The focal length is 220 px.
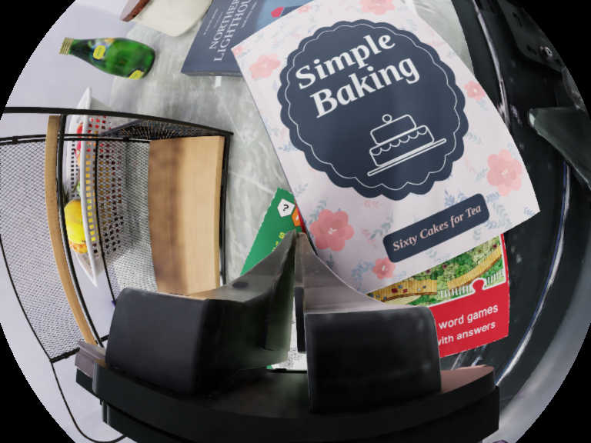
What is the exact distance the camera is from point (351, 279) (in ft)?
0.343

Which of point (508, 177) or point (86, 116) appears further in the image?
point (86, 116)

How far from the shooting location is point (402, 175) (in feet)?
0.315

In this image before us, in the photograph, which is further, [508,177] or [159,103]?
[159,103]

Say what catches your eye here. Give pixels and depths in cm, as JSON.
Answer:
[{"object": "wire mesh shelf", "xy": [173, 162], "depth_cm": 22.4}, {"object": "green glass bottle", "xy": [118, 61], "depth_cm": 18.6}]

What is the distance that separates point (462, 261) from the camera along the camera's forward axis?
10.1 centimetres

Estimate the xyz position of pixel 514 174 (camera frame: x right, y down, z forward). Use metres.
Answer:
(0.113, -0.024, 0.068)

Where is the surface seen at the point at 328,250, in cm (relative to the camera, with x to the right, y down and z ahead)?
(1.7, 1.5, 10.9)

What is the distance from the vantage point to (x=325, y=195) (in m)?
0.109

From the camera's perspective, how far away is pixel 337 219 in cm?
10.7

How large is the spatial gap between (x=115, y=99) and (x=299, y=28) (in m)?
0.512

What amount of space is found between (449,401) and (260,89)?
0.157 m

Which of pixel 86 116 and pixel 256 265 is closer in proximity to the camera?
pixel 256 265

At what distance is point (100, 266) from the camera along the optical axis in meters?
0.256

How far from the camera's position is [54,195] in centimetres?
6.8

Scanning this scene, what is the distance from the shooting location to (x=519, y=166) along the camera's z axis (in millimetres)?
65

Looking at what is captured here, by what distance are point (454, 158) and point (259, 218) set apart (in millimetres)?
167

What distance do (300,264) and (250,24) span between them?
0.232 m
